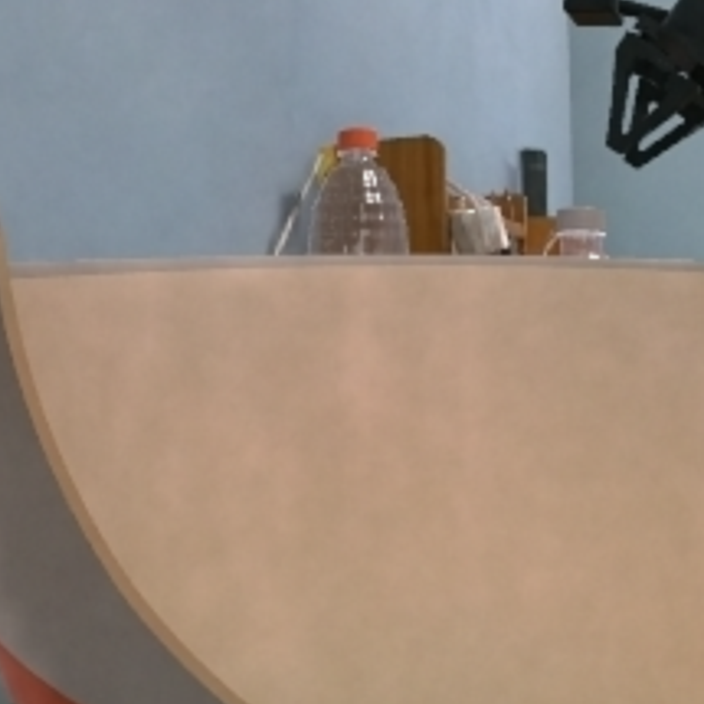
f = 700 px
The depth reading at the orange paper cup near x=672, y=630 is 81 millimeters.
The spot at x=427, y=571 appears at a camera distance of 93 millimeters.
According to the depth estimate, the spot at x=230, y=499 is 80 millimeters from the camera.
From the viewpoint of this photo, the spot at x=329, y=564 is 88 millimeters away.
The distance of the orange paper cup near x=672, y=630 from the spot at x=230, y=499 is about 61 millimeters.
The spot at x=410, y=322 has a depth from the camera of 93 millimeters.
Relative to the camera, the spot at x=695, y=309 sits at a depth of 82 millimeters.
